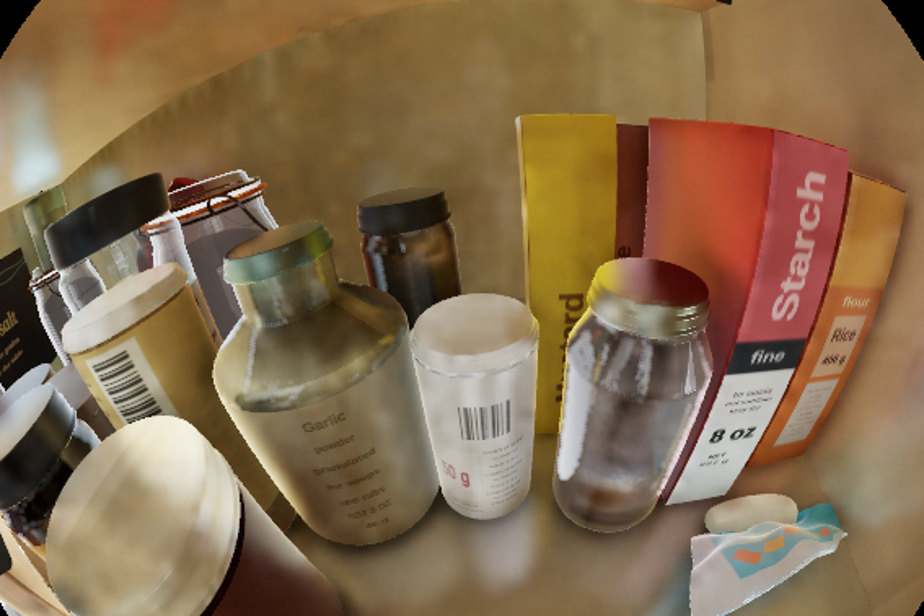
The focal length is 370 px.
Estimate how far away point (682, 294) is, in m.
0.080
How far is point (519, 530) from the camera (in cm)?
12.7
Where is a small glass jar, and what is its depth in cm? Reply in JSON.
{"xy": [642, 354], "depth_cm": 8.2}
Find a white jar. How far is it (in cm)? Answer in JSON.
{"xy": [478, 445], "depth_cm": 10.7}
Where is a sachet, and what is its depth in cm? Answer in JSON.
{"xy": [774, 541], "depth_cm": 7.1}
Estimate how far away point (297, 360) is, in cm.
8.8
